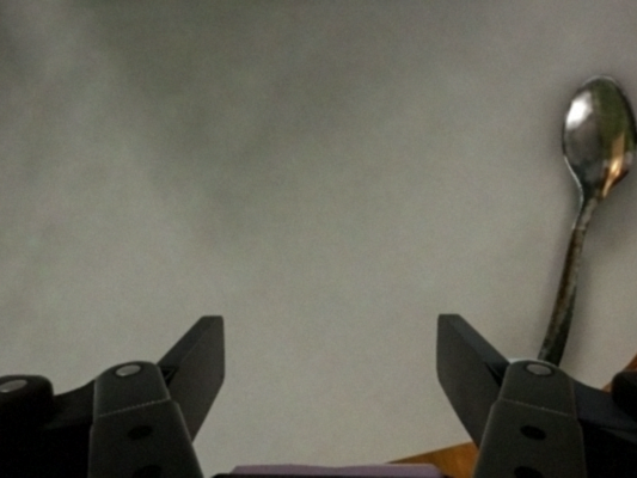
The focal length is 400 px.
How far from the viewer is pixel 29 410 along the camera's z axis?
7.0 centimetres

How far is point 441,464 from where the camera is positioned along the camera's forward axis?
103.5cm

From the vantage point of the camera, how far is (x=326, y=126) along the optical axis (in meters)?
0.185

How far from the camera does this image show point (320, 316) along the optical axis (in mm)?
203

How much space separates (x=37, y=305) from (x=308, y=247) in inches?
5.84

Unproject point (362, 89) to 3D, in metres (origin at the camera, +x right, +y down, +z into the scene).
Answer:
(0.020, -0.069, 0.181)

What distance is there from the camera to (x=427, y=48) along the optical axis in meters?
0.176

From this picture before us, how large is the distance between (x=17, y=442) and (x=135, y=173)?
14.8 cm

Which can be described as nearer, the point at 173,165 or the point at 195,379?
the point at 195,379

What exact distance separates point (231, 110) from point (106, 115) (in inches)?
2.38

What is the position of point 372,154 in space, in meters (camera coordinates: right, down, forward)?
(0.025, -0.040, 0.186)

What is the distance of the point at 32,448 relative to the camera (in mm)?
70

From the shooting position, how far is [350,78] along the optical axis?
18.1cm

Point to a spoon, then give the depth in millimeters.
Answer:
[599,103], 165 millimeters

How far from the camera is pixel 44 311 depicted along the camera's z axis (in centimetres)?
21.4

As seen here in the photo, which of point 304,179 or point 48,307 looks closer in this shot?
point 304,179

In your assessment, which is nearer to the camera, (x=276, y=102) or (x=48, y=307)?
(x=276, y=102)

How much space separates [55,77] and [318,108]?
4.94 inches
